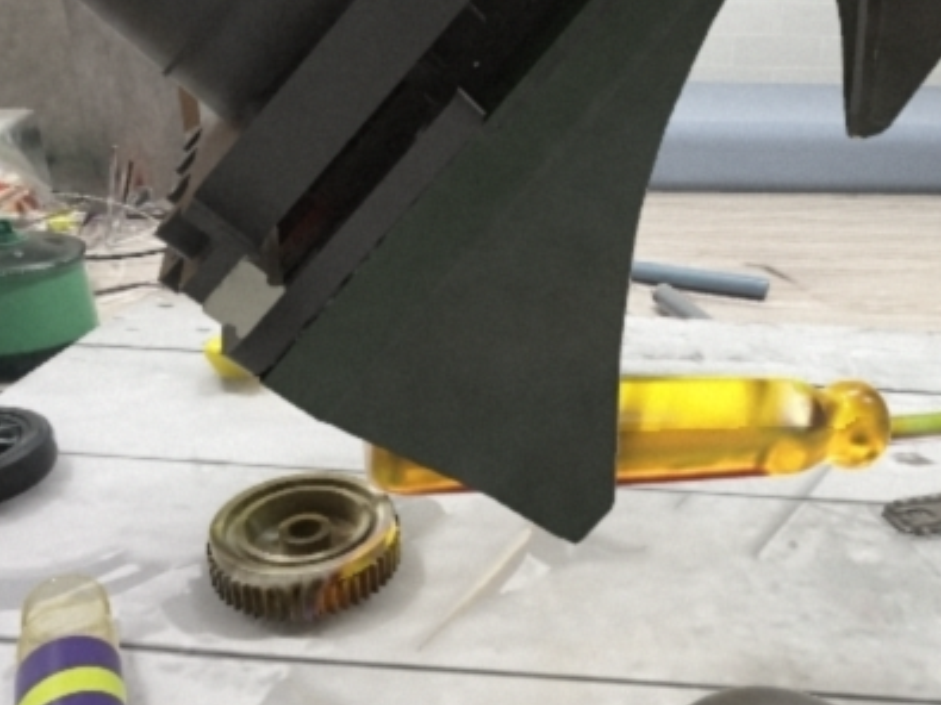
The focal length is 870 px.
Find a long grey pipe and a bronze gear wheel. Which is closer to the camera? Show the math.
Long grey pipe: at (711, 277), depth ≈ 143.1 cm
Bronze gear wheel: at (351, 553), depth ≈ 24.9 cm
Compare the depths: 24.9 < 143.1
Closer to the camera: bronze gear wheel
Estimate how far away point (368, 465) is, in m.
0.173
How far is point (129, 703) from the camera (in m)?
0.217
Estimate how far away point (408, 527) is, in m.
0.289
